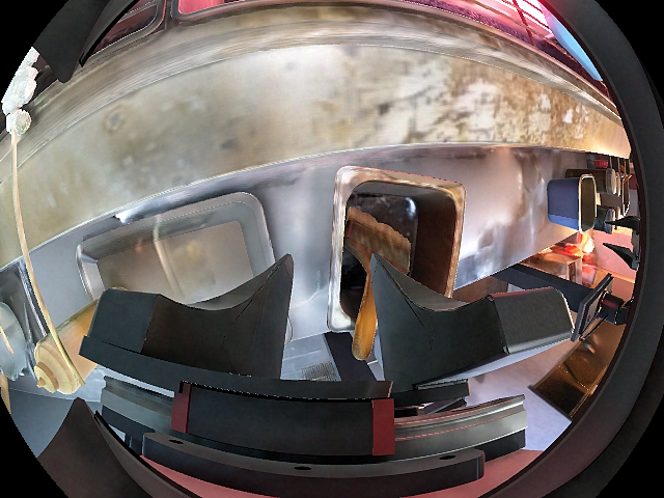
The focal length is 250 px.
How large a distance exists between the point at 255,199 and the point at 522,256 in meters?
0.542

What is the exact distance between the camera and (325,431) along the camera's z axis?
0.026m

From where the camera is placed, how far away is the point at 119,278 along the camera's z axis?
0.280 metres

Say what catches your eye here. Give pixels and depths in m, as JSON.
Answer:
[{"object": "blue-purple tub", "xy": [574, 212], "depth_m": 0.354}]

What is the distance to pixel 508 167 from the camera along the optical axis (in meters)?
0.388

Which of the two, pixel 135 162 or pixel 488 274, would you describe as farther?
pixel 488 274

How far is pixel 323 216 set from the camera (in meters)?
0.333

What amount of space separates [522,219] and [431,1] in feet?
1.547

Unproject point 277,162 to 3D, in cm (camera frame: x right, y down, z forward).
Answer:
(-3.2, -5.1, 14.0)

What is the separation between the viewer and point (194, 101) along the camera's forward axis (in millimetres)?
103

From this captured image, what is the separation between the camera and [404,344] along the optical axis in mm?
81

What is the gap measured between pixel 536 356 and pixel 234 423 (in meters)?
1.582

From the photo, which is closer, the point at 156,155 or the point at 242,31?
the point at 242,31

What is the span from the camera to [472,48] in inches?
4.35

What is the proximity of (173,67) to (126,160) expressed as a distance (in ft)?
0.199

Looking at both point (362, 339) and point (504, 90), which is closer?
point (504, 90)

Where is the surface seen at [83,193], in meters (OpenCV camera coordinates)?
(-0.165, -0.037, 0.104)

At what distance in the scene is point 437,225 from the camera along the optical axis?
301 millimetres
